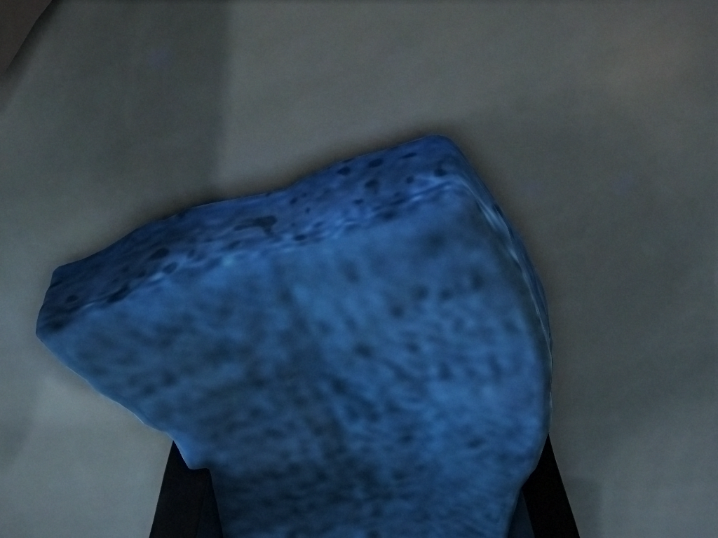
Q1. How far does the blue sponge near (x=346, y=416) lie from the point of view of this shot?
A1. It's about 108 millimetres away.

Q2. Which is at a greater distance from the camera, pixel (x=222, y=513) or pixel (x=472, y=174)?
A2. The more distant is pixel (x=222, y=513).

Q3. What is the Euclidean distance between pixel (x=472, y=174) and the blue sponge near (x=346, y=416)?
A3. It's about 41 millimetres.

Q4. Say the depth of pixel (x=66, y=301).
A4. Looks like 97 millimetres.

Q5. What's the range from the camera to pixel (x=181, y=244)?
A5. It's 96 millimetres away.

Q6. how far away is pixel (x=312, y=394) from the camera in this shot
A6. Pixel (x=312, y=394) sits about 105 millimetres away.

Q7. What's the 3D distance pixel (x=66, y=301) to pixel (x=245, y=291)?
A7. roughly 25 millimetres

Q8. What's the depth to pixel (x=245, y=291)?
A8. Its depth is about 93 millimetres.

